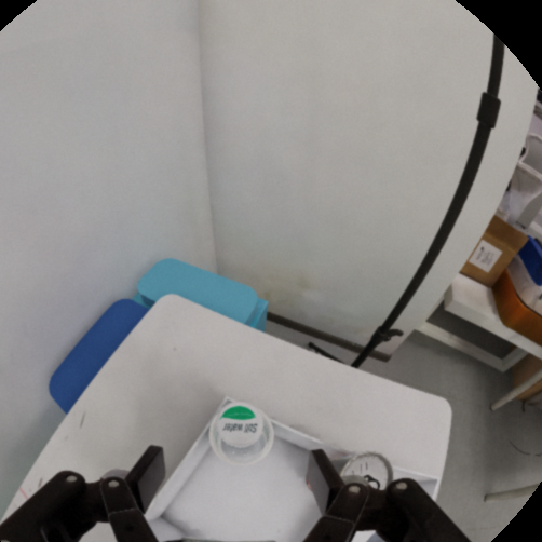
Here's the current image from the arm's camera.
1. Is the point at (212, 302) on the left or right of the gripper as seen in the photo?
Left.
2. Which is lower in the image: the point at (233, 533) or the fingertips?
The point at (233, 533).
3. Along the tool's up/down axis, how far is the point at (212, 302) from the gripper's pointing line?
11.1 cm up.
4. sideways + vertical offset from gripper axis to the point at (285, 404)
6.3 cm right / 4.8 cm down.
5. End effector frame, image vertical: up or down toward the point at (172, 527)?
Down.
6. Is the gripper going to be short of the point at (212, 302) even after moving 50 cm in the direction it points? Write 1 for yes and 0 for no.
0
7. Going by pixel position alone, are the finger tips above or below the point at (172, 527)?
Above.
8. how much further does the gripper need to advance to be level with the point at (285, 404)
21.4 cm.
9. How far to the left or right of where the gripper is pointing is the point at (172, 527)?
8.8 cm left.
